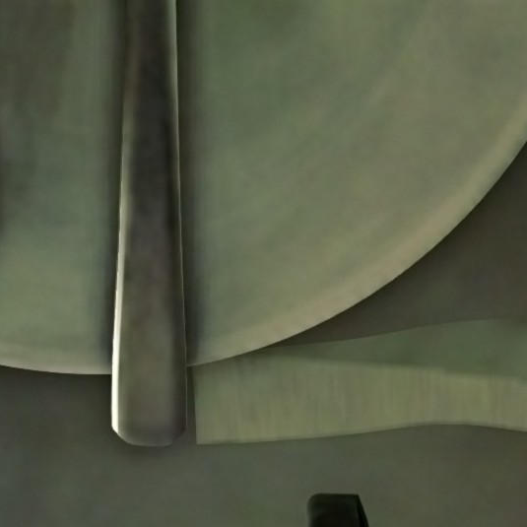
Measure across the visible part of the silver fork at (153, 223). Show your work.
Physical span ≈ 1.2 cm
Edge pixels: (118, 223), (181, 223)
Apparent span = 181 − 118 = 63 px
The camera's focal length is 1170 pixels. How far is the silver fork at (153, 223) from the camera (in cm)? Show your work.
Depth = focal length × physical span ÷ apparent span = 1170 × 1.2 ÷ 63 = 22.3 cm
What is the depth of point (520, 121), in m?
0.221
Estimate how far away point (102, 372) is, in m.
0.242
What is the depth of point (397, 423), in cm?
27.6
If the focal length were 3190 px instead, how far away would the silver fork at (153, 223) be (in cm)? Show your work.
Depth = focal length × physical span ÷ apparent span = 3190 × 1.2 ÷ 63 = 60.8 cm
